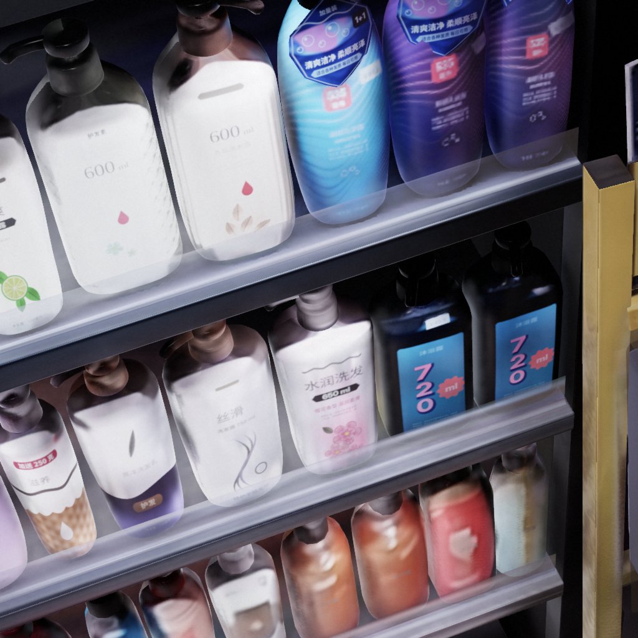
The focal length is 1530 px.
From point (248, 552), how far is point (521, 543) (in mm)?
302

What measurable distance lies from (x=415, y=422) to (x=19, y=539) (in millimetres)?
352

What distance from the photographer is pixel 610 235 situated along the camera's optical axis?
39.46 inches

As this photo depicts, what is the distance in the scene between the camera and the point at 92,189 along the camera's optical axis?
101.4 centimetres

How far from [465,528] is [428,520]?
1.42 inches

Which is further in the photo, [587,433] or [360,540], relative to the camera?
[360,540]

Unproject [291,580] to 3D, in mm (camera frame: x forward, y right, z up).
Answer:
(1478, -26, -254)

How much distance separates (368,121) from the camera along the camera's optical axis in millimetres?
1049

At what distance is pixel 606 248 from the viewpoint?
101.0cm

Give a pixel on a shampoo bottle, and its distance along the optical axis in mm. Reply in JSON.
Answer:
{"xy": [313, 363], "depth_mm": 1219}

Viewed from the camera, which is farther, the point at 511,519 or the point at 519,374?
the point at 511,519

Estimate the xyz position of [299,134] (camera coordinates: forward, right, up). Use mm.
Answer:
(1051, -14, 127)

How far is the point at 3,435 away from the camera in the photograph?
1183mm

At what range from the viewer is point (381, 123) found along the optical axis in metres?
1.06

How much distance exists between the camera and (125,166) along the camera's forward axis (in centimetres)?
100.9

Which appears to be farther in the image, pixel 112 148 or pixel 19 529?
pixel 19 529

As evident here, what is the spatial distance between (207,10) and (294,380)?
0.37 meters

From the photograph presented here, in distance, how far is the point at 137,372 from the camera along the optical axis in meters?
1.19
